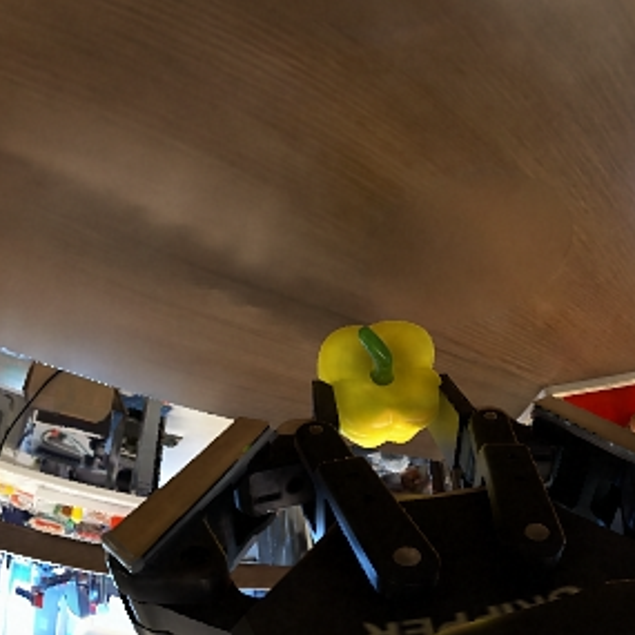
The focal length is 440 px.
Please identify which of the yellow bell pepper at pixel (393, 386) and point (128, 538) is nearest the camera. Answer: point (128, 538)
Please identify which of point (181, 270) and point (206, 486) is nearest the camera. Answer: point (206, 486)
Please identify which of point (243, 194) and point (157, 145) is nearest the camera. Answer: point (157, 145)
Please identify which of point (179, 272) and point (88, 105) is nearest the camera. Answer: point (88, 105)
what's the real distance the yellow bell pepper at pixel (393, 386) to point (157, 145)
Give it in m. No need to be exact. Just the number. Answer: 0.12
